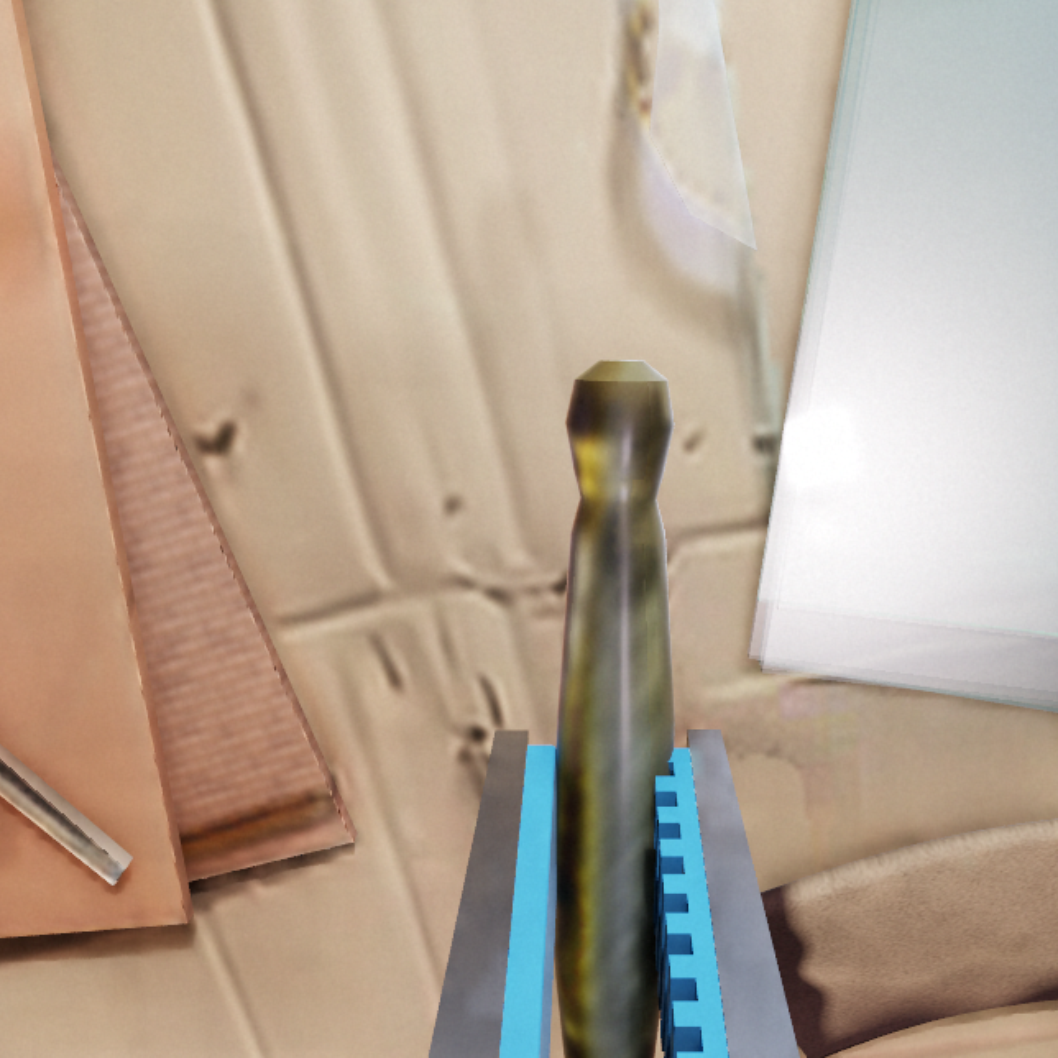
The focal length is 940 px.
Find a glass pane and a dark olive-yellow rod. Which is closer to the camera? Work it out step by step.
Glass pane: at (991, 656), depth: about 17.8 cm
Dark olive-yellow rod: at (615, 1011), depth: about 9.9 cm
Compare the depths: 9.9 < 17.8
Closer to the camera: dark olive-yellow rod
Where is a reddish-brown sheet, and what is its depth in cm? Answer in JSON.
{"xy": [273, 789], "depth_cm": 19.5}
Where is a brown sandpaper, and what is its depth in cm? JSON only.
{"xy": [917, 950], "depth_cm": 20.0}
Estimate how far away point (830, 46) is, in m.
0.163
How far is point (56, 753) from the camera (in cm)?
18.9
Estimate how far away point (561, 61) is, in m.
0.164
